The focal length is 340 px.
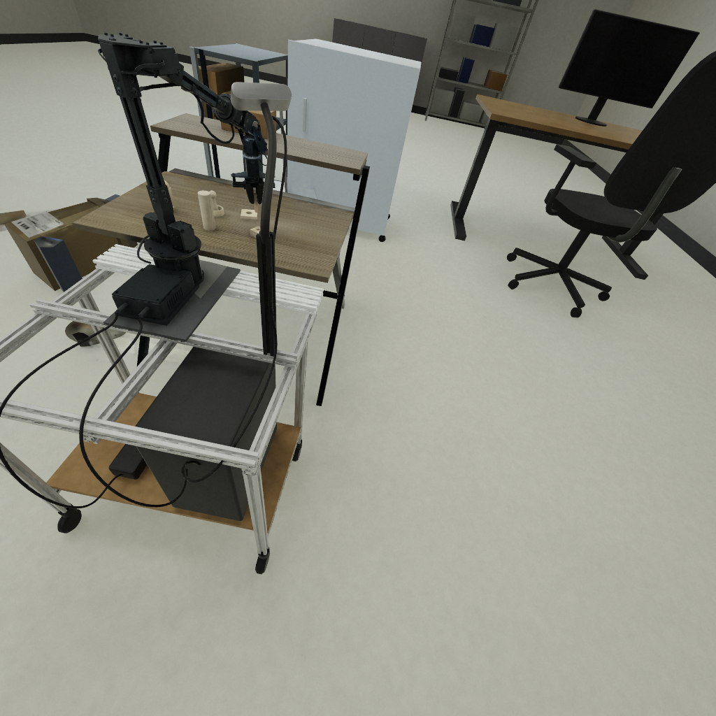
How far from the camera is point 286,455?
0.874m

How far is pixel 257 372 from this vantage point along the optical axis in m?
0.665

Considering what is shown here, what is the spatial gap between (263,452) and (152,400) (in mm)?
577

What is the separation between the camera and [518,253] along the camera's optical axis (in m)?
2.183

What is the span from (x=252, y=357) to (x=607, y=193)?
5.642 ft

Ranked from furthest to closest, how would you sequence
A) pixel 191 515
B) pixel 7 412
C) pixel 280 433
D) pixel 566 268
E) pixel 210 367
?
pixel 566 268 > pixel 280 433 > pixel 191 515 > pixel 210 367 > pixel 7 412

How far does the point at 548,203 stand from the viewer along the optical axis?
5.653 ft

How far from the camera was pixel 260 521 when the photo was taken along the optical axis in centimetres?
63.7

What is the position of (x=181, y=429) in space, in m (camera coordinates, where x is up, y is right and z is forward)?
(-0.118, -0.290, 0.556)

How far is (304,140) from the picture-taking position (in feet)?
3.729

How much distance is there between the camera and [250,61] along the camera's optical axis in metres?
1.616

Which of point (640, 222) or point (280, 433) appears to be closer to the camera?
point (280, 433)

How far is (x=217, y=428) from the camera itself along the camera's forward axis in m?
0.567

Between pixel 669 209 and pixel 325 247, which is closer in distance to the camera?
pixel 325 247

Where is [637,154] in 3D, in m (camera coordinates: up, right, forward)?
(0.819, 1.126, 1.365)

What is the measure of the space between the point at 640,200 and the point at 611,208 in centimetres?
30.9

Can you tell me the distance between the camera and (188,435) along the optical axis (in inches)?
21.67

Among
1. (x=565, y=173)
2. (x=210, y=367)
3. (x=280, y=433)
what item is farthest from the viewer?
(x=565, y=173)

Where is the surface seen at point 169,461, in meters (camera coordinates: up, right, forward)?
(-0.177, -0.323, 0.581)

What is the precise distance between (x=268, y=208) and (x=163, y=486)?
1.855 ft

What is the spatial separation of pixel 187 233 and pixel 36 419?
15.30 inches

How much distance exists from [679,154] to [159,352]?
1.992 m

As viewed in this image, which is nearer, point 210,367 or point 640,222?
point 210,367
